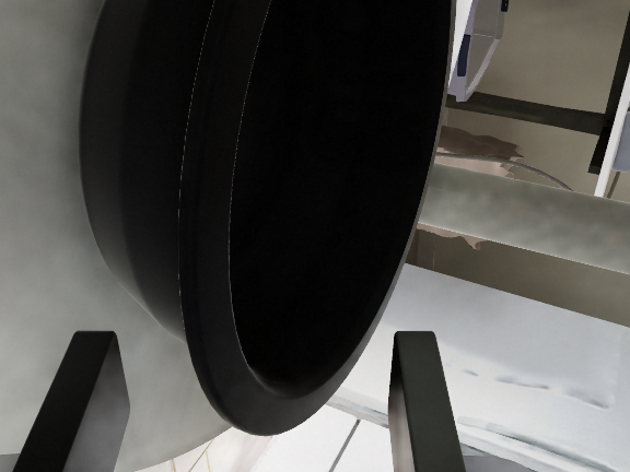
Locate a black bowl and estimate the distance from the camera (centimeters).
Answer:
[292, 137], 28.4 centimeters

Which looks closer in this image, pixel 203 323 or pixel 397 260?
pixel 203 323

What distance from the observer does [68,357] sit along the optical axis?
0.12m

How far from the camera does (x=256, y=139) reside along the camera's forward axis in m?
0.26

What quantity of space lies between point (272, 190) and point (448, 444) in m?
0.19

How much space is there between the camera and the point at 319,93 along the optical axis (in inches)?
11.13

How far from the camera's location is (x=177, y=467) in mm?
1603

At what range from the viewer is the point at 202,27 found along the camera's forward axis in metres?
0.14

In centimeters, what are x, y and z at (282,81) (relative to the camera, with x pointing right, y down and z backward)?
(-1.2, -5.9, -26.5)

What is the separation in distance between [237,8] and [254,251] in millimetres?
152

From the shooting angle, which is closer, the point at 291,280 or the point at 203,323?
the point at 203,323

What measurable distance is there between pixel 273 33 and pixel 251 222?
7.1 centimetres

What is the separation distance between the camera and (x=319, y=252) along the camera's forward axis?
0.905 feet

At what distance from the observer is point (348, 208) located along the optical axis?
11.15 inches

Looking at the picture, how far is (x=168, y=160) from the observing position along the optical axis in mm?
148

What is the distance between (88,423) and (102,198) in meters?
0.07

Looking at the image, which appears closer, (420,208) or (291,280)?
(291,280)

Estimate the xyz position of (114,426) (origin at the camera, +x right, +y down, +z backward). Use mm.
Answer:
(-36, 34, -123)
